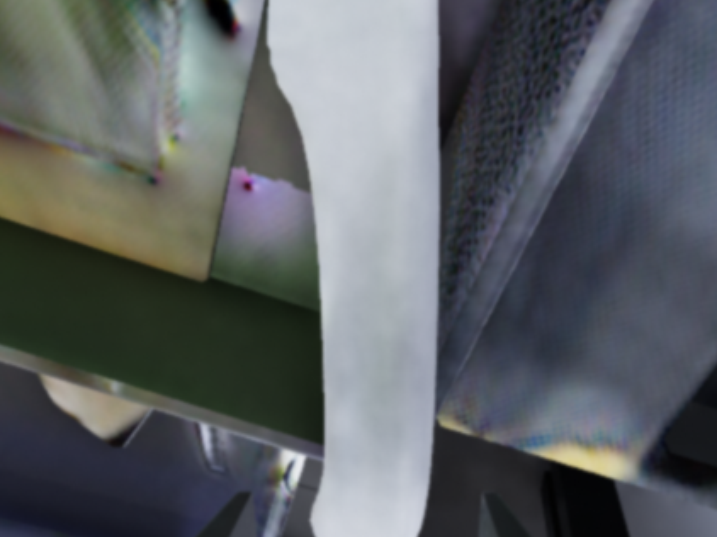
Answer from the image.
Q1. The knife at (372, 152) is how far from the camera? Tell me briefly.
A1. It's 11.1 cm away.

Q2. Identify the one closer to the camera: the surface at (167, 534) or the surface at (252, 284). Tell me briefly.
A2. Pretty sure it's the surface at (252, 284).

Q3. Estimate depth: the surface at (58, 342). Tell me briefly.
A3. It's about 16.6 cm away.

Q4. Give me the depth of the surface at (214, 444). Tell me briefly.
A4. Depth: 24.1 cm.

